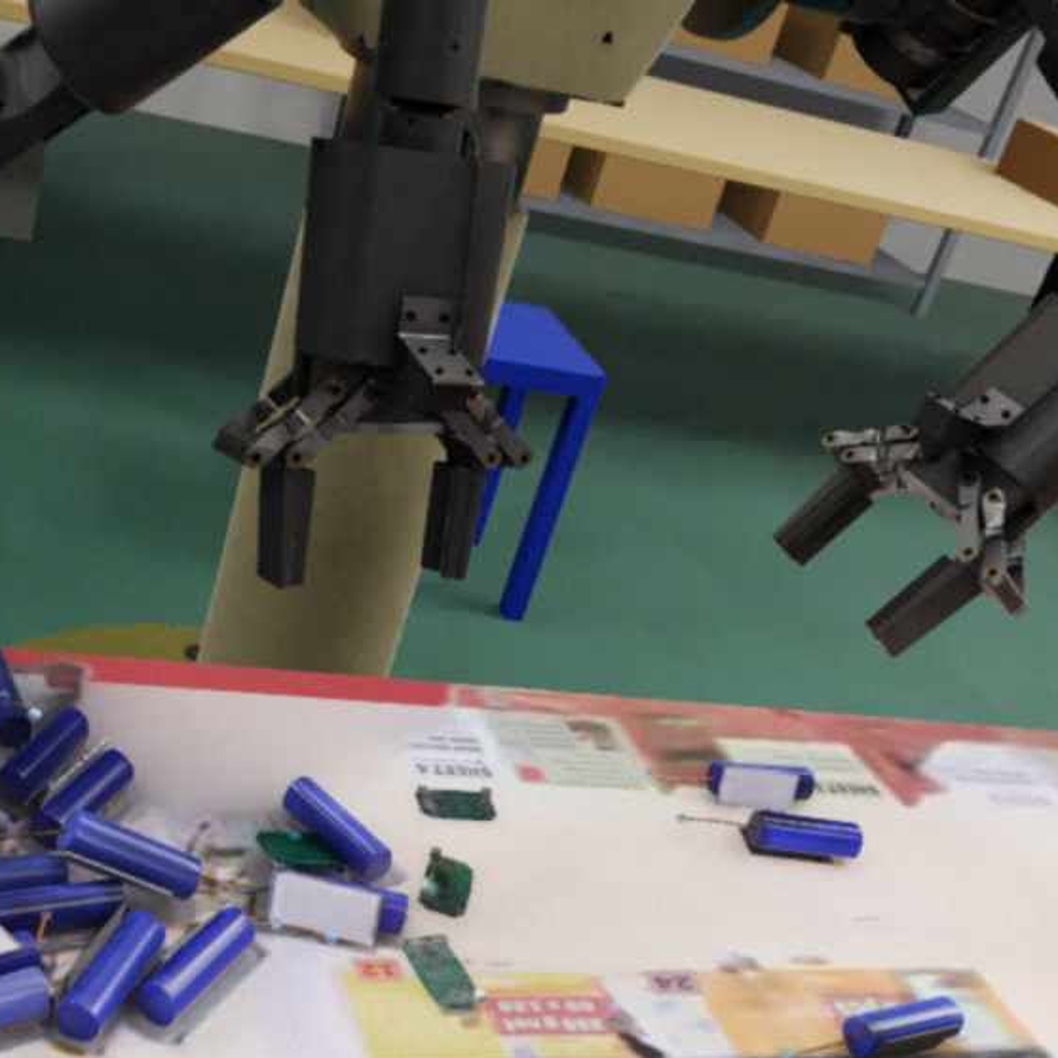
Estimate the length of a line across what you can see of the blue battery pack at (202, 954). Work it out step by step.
Real size ≈ 6.5 cm
Edge pixels: (142, 1015), (244, 913)
Size in pixels = √((244 - 142)² + (1015 - 913)²) = 144 px
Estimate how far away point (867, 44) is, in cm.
121.9
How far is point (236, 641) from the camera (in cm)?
121.4
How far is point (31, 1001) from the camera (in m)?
0.609
